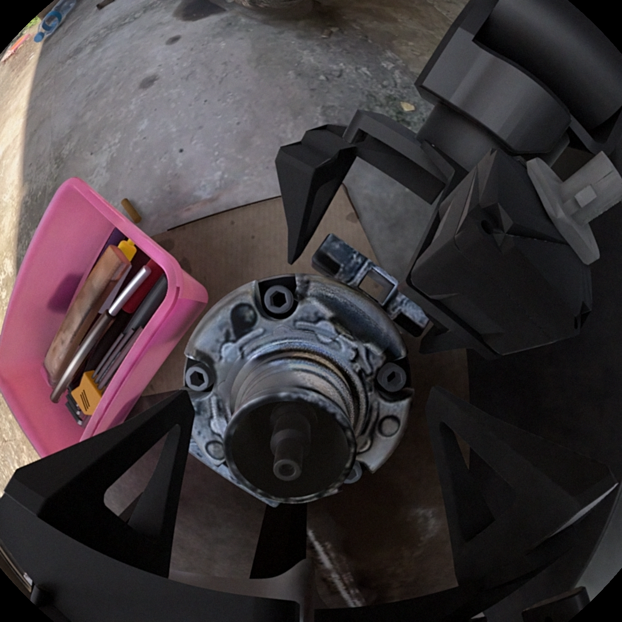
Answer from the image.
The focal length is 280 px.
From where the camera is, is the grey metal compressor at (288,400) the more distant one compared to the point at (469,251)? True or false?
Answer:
True.
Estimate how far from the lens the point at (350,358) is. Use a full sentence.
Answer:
The distance between the camera and the point at (350,358) comes out to 117 mm.
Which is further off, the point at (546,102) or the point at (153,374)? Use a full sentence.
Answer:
Of the point at (546,102) and the point at (153,374), the one sitting further away is the point at (153,374).
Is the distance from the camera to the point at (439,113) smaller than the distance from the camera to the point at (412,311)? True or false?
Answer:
True.
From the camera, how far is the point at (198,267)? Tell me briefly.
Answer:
The scene depth at the point at (198,267) is 301 mm.
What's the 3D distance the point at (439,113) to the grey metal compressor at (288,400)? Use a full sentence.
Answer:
The Euclidean distance from the point at (439,113) to the grey metal compressor at (288,400) measures 118 mm.
